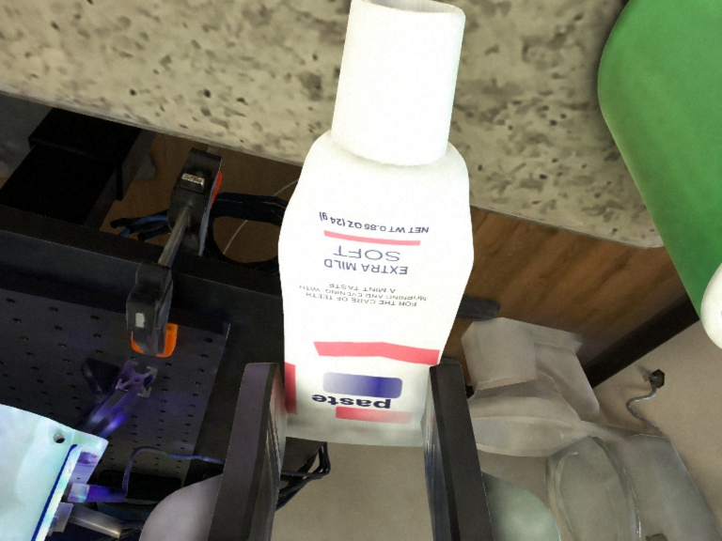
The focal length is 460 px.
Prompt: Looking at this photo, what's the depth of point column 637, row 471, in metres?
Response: 1.444 m.

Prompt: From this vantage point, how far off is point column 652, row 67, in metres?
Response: I'd say 0.107 m.

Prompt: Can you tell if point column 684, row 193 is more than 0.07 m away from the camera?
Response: yes

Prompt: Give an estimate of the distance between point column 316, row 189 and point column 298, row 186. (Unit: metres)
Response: About 0.007 m, straight-line.

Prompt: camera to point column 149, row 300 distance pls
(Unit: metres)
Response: 0.250 m.

